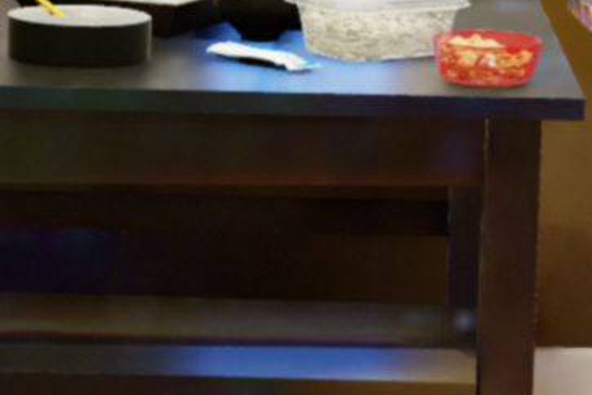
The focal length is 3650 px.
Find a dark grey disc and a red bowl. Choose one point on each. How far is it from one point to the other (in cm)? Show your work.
Dark grey disc: at (80, 25), depth: about 393.1 cm
Red bowl: at (491, 59), depth: about 390.6 cm
Difference across the image: about 44.4 cm
Depth difference = 393.1 - 390.6 = 2.5 cm
Distance = sqrt(difference across the image^2 + depth difference^2) = sqrt(44.4^2 + 2.5^2) = 44.5 cm
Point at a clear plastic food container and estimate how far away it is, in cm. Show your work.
Pixel: (353, 17)
Edge pixels: (302, 24), (454, 14)
Apparent size = sqrt((454 - 302)^2 + (24 - 14)^2) = 152 px
Physical size: about 17.1 cm
Depth = focal length * physical size / apparent size = 3650 * 17.1 / 152 = 410.6 cm
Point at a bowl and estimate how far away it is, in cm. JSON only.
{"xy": [268, 18], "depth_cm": 413.9}
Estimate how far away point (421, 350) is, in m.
3.947
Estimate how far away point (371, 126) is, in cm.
387.6
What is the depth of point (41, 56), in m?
3.939
